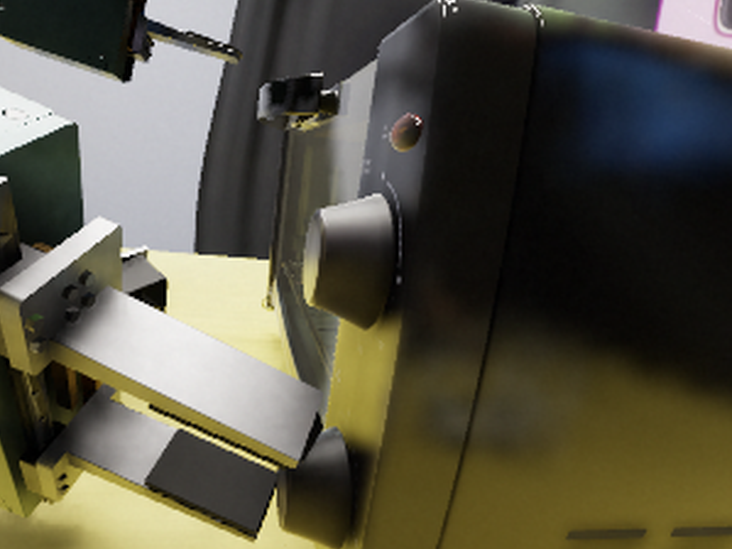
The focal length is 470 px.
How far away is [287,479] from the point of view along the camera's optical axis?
131mm

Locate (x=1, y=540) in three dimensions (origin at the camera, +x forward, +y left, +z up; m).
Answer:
(0.172, 0.155, -0.112)

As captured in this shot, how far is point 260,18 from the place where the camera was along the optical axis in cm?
108.8

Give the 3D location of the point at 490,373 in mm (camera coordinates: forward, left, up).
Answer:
(111, -28, -24)

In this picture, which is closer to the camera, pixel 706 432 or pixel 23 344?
pixel 23 344

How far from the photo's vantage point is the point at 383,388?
113 millimetres

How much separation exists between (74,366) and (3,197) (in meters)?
0.05

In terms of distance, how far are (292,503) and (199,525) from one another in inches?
4.20

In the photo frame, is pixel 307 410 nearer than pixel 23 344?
No

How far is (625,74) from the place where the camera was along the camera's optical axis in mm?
111

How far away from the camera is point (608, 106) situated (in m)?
0.11

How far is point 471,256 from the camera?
0.10m

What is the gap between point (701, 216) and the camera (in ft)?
0.39

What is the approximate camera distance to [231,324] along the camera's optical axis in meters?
0.47

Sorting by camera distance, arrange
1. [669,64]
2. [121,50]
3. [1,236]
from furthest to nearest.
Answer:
[121,50], [669,64], [1,236]

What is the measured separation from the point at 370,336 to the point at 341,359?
0.102 feet

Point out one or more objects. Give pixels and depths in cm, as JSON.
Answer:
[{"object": "black toaster oven", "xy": [649, 216], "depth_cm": 11.6}]
